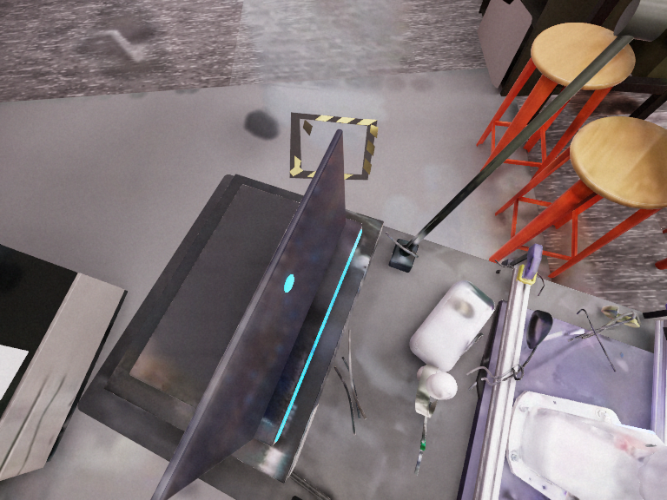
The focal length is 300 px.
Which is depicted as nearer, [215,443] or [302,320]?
[215,443]

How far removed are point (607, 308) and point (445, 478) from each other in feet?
1.50

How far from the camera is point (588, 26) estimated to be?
44.40 inches

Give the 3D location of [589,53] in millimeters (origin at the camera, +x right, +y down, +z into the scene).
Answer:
(926, -712, 1075)

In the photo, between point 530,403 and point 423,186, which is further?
point 423,186

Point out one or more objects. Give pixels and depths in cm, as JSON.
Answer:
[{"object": "stool", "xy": [606, 150], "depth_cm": 91.7}, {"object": "open laptop computer", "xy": [255, 326], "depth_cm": 29.2}]

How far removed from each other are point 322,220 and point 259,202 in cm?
25.5

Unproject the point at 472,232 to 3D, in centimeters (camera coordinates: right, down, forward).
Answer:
(71.7, -9.2, 153.7)

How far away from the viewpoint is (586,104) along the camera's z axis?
113.4 centimetres

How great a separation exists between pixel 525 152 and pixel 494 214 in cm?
46.8

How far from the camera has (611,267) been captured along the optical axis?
1.42 metres

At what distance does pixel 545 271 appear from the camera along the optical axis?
1.44 meters

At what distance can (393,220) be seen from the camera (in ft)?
5.22

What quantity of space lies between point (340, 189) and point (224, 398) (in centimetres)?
29.6

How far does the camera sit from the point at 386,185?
1680 millimetres

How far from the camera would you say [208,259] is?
0.56m

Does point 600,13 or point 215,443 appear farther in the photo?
point 600,13

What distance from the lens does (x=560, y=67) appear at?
106.0 cm
